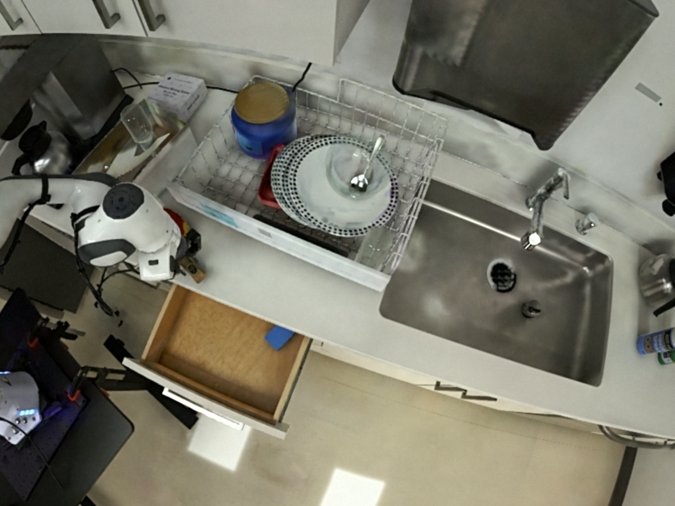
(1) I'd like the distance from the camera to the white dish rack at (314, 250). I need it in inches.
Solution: ~29.4 inches.
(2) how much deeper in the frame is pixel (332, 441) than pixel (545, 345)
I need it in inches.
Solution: ~20.4 inches.
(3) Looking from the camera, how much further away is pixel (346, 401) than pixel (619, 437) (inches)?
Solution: ~29.5 inches.
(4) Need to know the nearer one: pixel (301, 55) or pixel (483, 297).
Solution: Pixel (301, 55).
